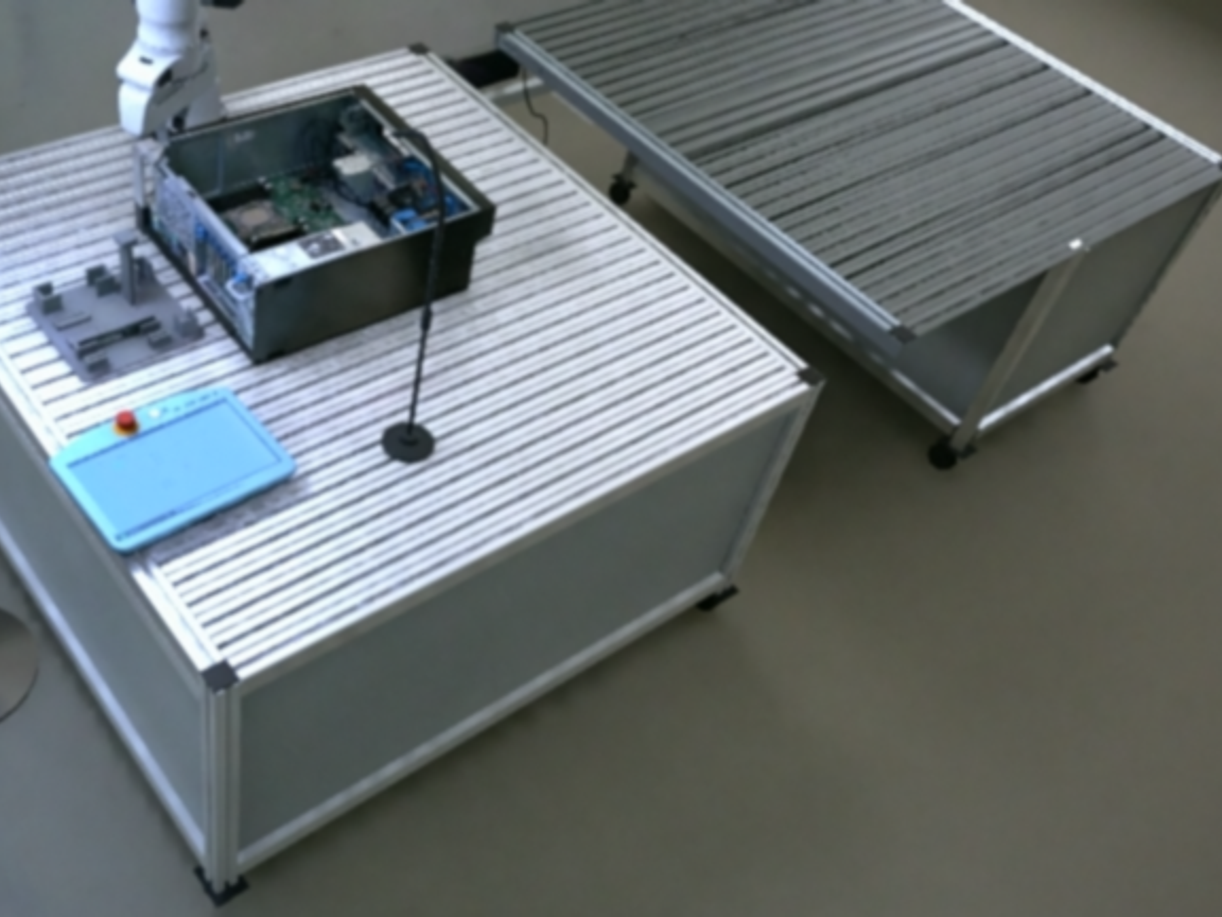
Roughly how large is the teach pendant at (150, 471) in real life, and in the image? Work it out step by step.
Actual size ≈ 29.8 cm
Edge pixels: (78, 506), (258, 421)
Apparent size = √((258 − 78)² + (506 − 421)²) = 199 px
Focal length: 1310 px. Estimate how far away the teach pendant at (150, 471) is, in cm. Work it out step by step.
Depth = focal length × actual size / apparent size = 1310 × 29.8 / 199 = 196.2 cm
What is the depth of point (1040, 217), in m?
2.691
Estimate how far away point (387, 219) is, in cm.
229.7
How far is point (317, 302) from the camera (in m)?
2.087
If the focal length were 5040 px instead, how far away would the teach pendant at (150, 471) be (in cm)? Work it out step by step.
Depth = focal length × actual size / apparent size = 5040 × 29.8 / 199 = 754.7 cm
